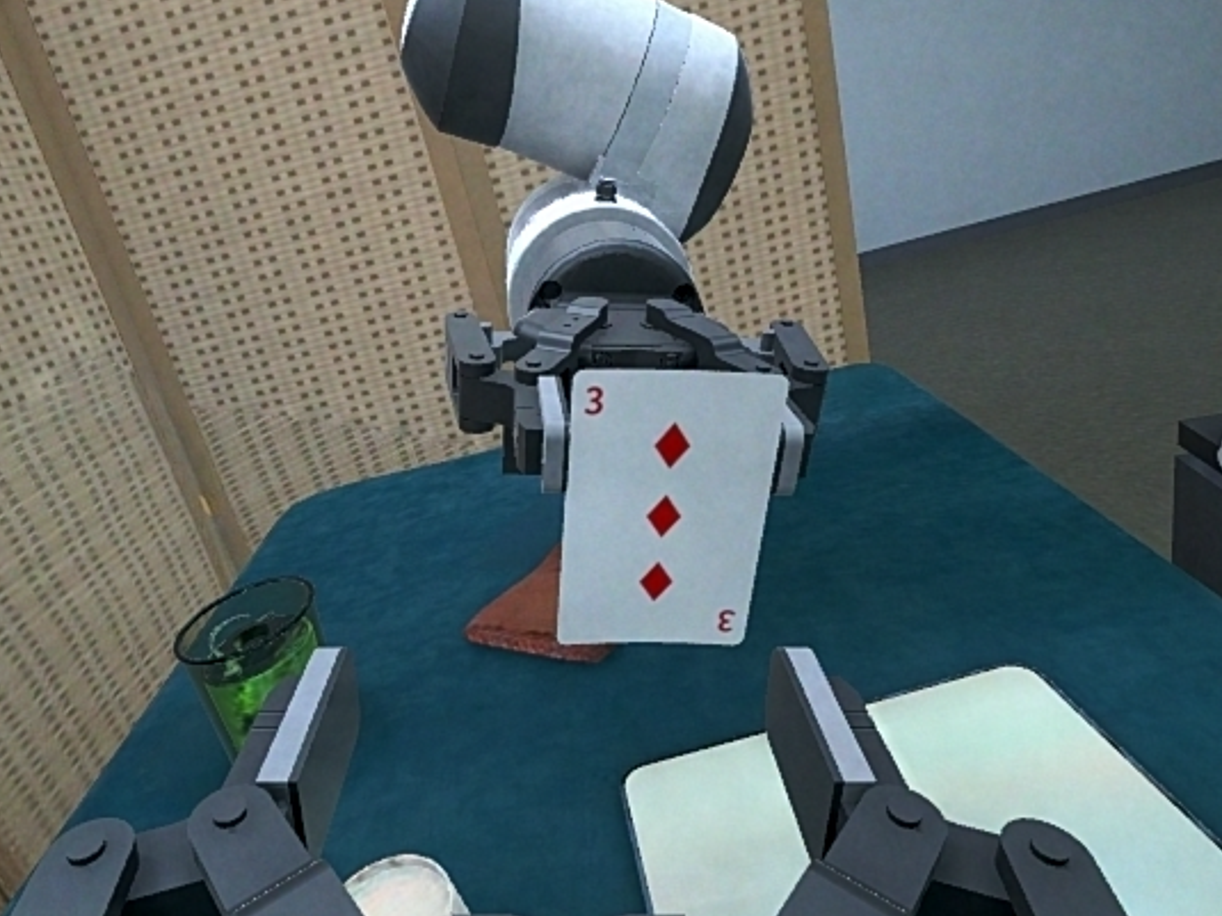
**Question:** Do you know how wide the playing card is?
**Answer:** ~5.7 cm.

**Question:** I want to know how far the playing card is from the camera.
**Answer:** ~22.3 cm.

